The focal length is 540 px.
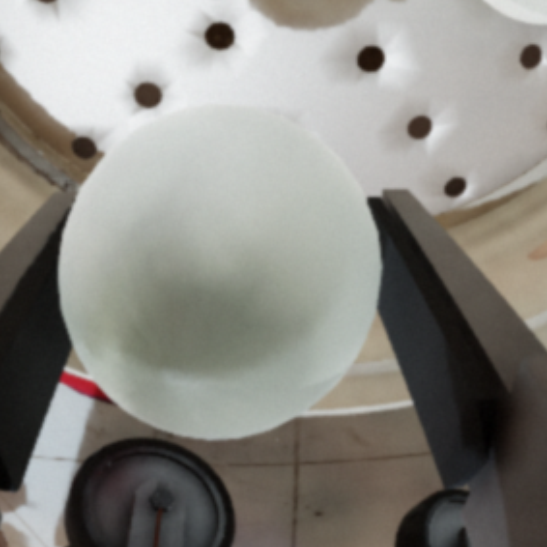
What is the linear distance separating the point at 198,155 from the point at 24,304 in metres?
0.024

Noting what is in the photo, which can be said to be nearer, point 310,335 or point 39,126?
point 310,335

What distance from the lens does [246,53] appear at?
151 mm

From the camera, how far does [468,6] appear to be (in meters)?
0.144

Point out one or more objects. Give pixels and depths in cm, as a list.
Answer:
- white boiled egg [252, 281]: 4.7 cm

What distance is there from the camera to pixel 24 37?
141mm

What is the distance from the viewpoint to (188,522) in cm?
43.9

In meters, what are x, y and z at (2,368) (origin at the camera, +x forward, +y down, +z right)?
(0.044, 0.009, -0.024)

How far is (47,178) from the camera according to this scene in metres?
0.167

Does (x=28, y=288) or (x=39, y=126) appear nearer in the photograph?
(x=28, y=288)

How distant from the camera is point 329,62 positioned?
155 mm

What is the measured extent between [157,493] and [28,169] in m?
0.337

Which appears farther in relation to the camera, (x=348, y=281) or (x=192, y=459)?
(x=192, y=459)

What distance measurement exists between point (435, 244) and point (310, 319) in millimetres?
24

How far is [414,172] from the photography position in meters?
0.182

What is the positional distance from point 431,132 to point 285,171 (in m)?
0.134

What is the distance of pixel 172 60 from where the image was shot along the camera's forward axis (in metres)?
0.151

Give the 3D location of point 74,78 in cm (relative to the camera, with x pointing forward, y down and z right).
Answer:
(15.1, -5.9, -6.1)
